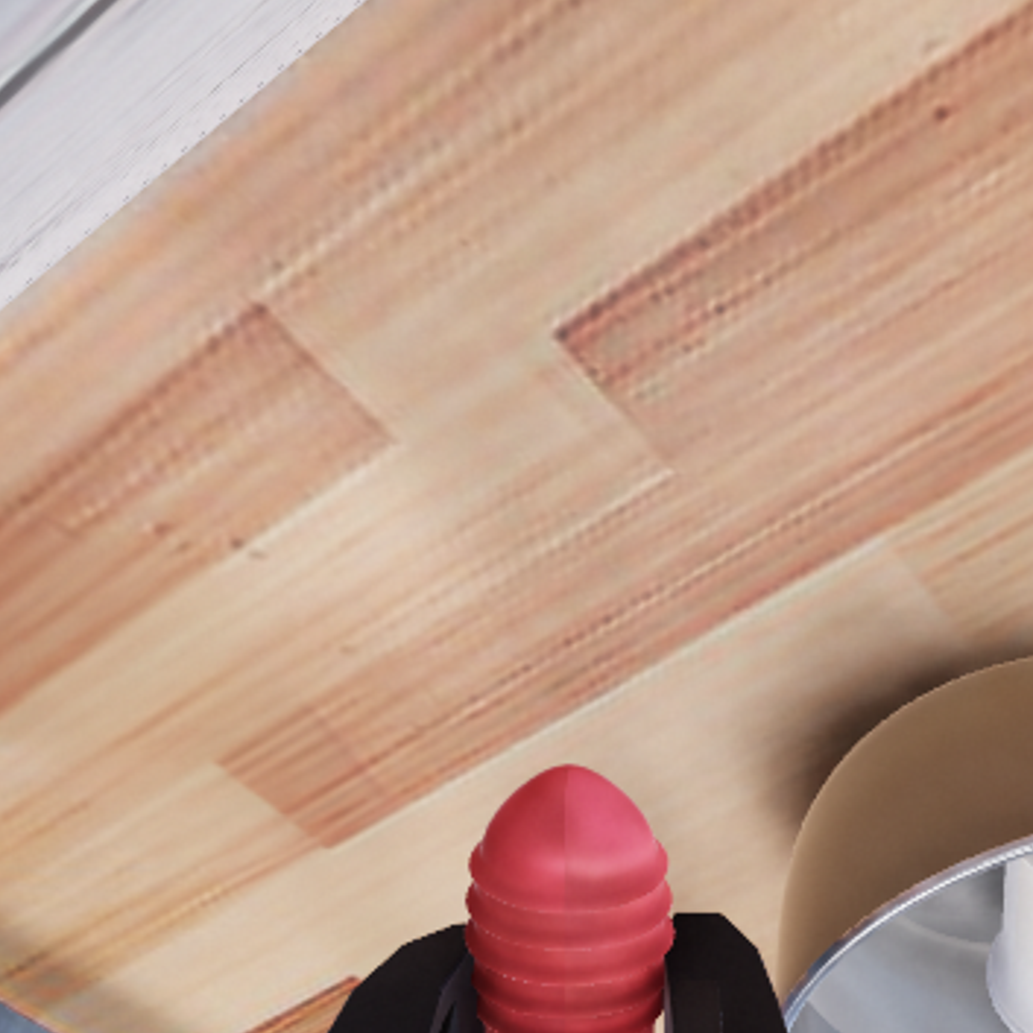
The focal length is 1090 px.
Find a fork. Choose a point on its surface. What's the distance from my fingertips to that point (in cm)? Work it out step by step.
Where the fingertips would meet: pixel (572, 1010), depth ≈ 14.0 cm
Fork: pixel (589, 914), depth ≈ 12.6 cm
Ahead = object depth - fingertip depth = 12.6 - 14.0 = -1.4 cm
Right of the fingertips ≈ 0.3 cm
Down from the fingertips ≈ -1.9 cm
Total distance = √(ahead² + right² + down²) = √((-1.4)² + 0.3² + (-1.9)²) = 2.4 cm
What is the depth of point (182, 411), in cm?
16.7
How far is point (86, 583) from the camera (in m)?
0.183
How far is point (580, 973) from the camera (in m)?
0.128
